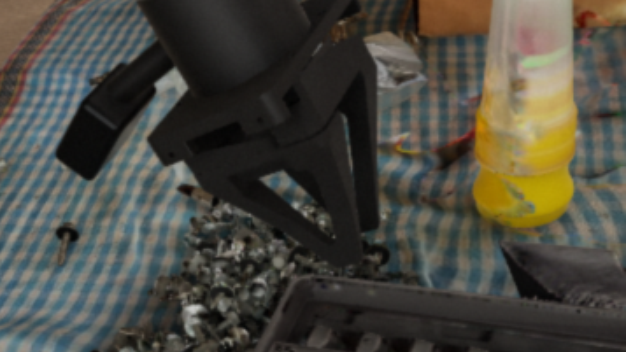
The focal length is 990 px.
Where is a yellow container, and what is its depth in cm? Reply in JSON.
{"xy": [507, 207], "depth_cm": 53.6}
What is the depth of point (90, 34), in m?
0.86
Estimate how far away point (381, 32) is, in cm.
76.0
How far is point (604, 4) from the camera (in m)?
0.69
